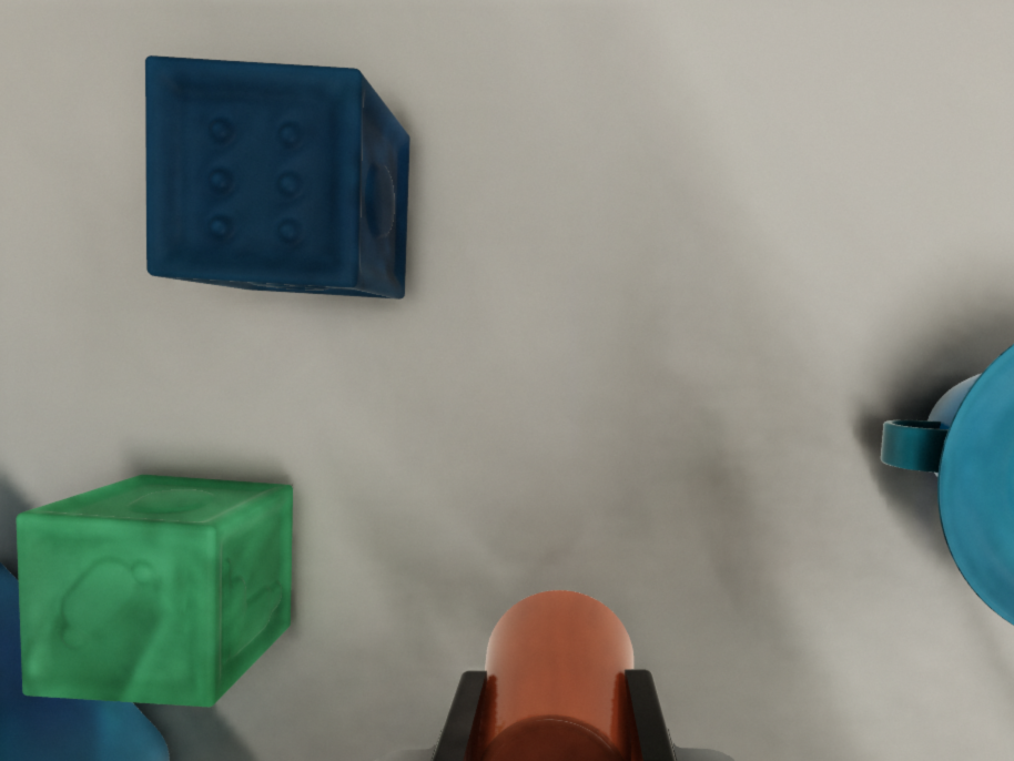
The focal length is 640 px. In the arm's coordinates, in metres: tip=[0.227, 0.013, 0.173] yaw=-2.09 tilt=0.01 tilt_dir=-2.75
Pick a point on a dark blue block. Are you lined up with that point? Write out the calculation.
Dark blue block: pixel (298, 224)
Going straight down, the gripper lands at: (558, 584)
Offset right in the image ≈ -0.068 m
Offset up in the image ≈ 0.119 m
Image right, in the arm's axes = (cos(yaw), sin(yaw)) = (cos(-2.09), sin(-2.09)) = (-0.496, -0.868)
Image up, in the arm's axes = (-sin(yaw), cos(yaw)) = (0.868, -0.496)
Move = offset right · image right + offset up · image up = -0.068 · (-0.496, -0.868) + 0.119 · (0.868, -0.496) = (0.137, 0.000) m
Goal = tip + move = (0.227, 0.013) + (0.137, 0.000) = (0.364, 0.013) m
Length of the move = √(0.137² + 0.000²) = 0.137 m
Lined up (within 0.02 m)? 0.137 ≥ 0.02, so no
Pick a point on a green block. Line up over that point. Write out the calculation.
Green block: pixel (145, 596)
Going straight down, the gripper lands at: (558, 584)
Offset right in the image ≈ -0.116 m
Offset up in the image ≈ 0.017 m
Image right, in the arm's axes = (cos(yaw), sin(yaw)) = (cos(-2.09), sin(-2.09)) = (-0.496, -0.868)
Image up, in the arm's axes = (-sin(yaw), cos(yaw)) = (0.868, -0.496)
Move = offset right · image right + offset up · image up = -0.116 · (-0.496, -0.868) + 0.017 · (0.868, -0.496) = (0.072, 0.092) m
Goal = tip + move = (0.227, 0.013) + (0.072, 0.092) = (0.299, 0.105) m
Length of the move = √(0.072² + 0.092²) = 0.117 m
Lined up to begin with (within 0.02 m)? 0.117 ≥ 0.02, so no
